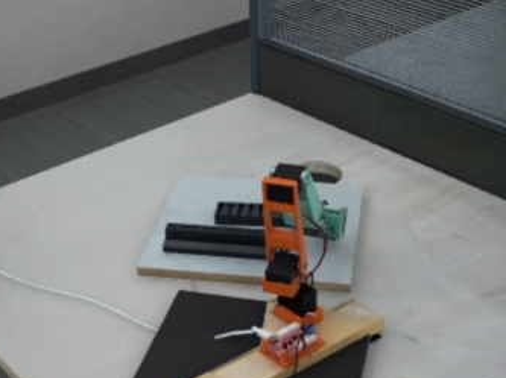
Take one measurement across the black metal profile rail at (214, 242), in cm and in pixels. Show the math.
Actual size ~ 4.3 cm
Opposite edges: (214, 256), (216, 226)
Size in the image = sqrt((216 - 214)**2 + (256 - 226)**2) = 30 px
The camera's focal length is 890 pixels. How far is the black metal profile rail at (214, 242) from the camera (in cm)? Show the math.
Depth = focal length * actual size / size in the image = 890 * 4.3 / 30 = 127.6 cm
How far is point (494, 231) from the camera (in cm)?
126.6
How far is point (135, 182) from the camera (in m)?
1.442
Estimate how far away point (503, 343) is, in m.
1.058
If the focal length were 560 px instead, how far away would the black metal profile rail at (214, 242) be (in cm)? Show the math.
Depth = focal length * actual size / size in the image = 560 * 4.3 / 30 = 80.3 cm
